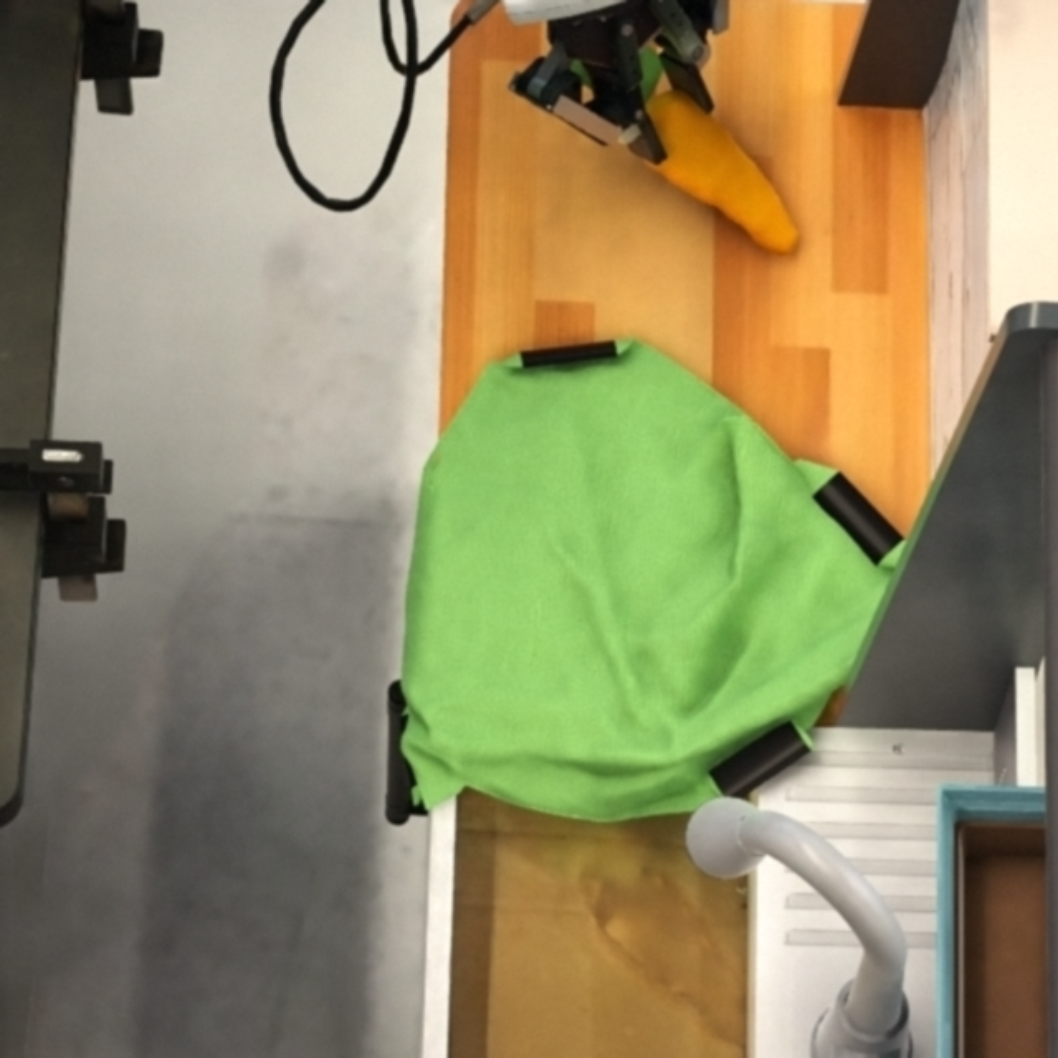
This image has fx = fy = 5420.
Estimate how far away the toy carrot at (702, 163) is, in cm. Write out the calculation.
True size ≈ 3.7 cm
Edge pixels: (678, 185), (732, 137)
Size in the image = √((732 - 678)² + (185 - 137)²) = 72 px
Depth = focal length × true size / size in the image = 5420 × 3.7 / 72 = 278.5 cm
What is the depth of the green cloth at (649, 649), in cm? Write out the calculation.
True size ≈ 23.4 cm
Edge pixels: (638, 817), (669, 358)
Size in the image = √((669 - 638)² + (817 - 358)²) = 460 px
Depth = focal length × true size / size in the image = 5420 × 23.4 / 460 = 275.7 cm
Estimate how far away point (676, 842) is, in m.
2.745
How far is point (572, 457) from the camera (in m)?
2.702
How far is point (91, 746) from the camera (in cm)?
323.3
